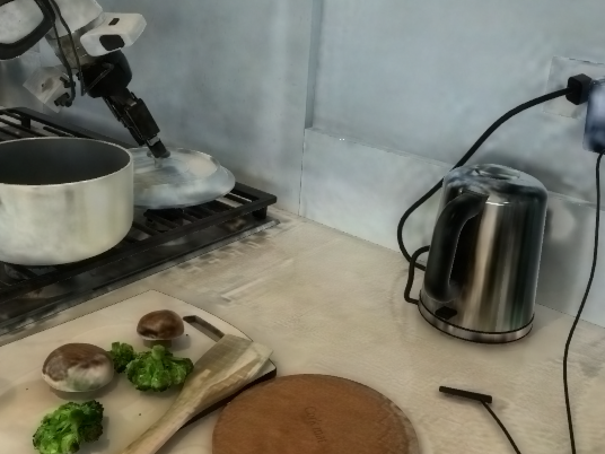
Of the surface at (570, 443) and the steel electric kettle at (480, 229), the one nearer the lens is the surface at (570, 443).
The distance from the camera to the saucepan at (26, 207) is 74.9cm.
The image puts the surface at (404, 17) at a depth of 92.0cm.
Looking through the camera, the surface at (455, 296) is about 76.7cm away.
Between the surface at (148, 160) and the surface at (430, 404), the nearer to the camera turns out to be the surface at (430, 404).
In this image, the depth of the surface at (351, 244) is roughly 102.9cm.
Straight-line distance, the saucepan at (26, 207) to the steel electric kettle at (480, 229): 50.6cm.
